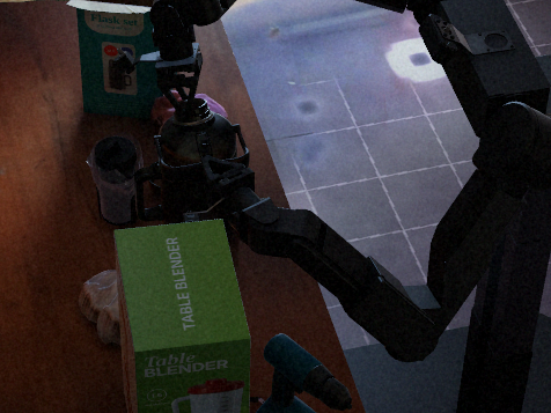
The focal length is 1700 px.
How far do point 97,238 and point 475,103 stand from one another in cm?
72.0

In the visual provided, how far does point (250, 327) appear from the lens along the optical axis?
2.91 metres

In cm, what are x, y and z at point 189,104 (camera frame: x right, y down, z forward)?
(-14.5, -17.1, 286.9)

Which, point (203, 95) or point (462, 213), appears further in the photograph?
point (203, 95)

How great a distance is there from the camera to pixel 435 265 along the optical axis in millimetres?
2834

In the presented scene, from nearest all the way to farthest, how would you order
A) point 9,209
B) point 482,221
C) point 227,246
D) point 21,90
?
point 227,246 → point 482,221 → point 9,209 → point 21,90

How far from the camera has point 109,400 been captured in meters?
2.79

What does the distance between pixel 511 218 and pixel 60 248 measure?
0.81m

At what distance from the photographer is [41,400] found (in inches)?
109.94

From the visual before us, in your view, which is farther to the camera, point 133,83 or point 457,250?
point 133,83

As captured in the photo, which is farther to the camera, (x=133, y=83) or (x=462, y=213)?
(x=133, y=83)

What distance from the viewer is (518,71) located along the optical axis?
2.81 meters

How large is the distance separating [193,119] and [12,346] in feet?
1.59

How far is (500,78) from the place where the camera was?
280.1 cm

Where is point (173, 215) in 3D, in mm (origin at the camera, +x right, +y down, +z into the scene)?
(-178, 16, 2983)

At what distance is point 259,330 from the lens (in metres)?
2.90

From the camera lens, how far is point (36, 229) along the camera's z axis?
306.0cm

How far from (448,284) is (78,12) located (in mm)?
858

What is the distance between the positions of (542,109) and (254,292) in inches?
23.30

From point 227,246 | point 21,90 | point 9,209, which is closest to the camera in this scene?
point 227,246

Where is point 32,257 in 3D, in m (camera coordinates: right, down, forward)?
(-0.424, 0.089, 3.013)

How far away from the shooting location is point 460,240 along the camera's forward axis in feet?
9.09

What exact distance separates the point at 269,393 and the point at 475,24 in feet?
2.36
